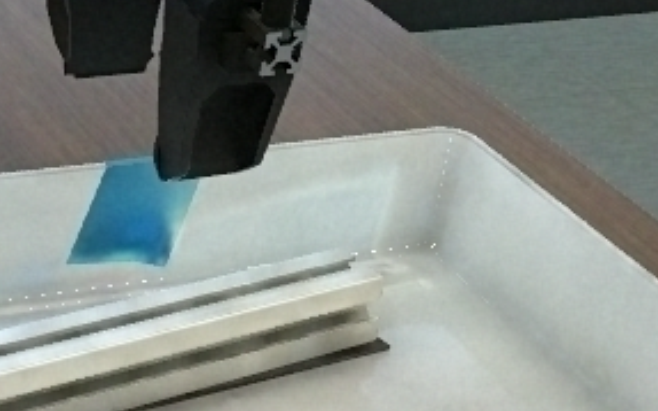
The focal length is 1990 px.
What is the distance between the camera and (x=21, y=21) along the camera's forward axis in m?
0.744

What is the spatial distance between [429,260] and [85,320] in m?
0.130

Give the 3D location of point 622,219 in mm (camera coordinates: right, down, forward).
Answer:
(92, 4, 622)

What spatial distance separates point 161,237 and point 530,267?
0.102 metres

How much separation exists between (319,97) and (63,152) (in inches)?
4.08

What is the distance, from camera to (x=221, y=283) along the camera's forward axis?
50.8cm

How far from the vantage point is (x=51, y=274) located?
0.538 metres

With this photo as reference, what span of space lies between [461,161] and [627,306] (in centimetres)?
9.1

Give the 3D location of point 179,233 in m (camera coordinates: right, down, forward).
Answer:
(-0.041, 0.008, 0.553)

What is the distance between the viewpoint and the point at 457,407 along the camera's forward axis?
0.502 metres

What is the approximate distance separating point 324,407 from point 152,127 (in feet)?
0.621

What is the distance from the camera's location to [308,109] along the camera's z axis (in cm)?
68.7

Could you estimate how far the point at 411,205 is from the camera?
22.96 inches

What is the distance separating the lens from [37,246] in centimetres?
53.6

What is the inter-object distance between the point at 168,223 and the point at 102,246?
0.065 feet

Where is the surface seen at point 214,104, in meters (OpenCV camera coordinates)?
(-0.025, -0.022, 0.440)

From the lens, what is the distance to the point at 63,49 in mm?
481

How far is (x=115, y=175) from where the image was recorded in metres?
0.544
